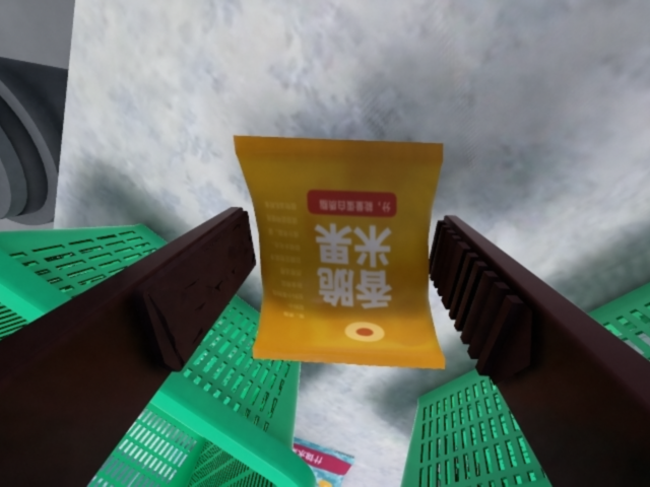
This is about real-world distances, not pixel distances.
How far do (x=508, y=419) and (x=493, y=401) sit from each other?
1.7 cm

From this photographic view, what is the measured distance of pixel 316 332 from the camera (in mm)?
79

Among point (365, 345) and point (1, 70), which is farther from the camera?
point (1, 70)

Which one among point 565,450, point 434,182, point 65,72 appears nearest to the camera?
point 565,450

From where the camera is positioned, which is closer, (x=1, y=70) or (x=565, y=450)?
(x=565, y=450)

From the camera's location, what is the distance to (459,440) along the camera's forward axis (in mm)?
145

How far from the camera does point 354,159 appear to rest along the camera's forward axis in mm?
69

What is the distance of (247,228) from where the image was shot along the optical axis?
0.080 meters

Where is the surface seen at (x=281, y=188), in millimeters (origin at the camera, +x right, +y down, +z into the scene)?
(-12, -16, 69)

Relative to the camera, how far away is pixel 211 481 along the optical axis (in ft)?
0.813

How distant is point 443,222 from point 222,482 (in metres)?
0.300

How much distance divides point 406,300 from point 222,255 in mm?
54

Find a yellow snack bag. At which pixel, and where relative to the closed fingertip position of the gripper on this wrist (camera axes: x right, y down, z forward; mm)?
(351, 271), offset (1, 9, -15)

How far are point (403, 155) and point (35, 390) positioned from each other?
0.267 feet

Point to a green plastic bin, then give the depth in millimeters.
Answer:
(614, 317), 120 millimeters

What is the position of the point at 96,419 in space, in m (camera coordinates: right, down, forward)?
(-0.033, 0.026, 0.038)

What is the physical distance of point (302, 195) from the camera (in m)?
0.068

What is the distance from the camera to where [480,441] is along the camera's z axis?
133 mm

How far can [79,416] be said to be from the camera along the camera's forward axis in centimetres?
3.6
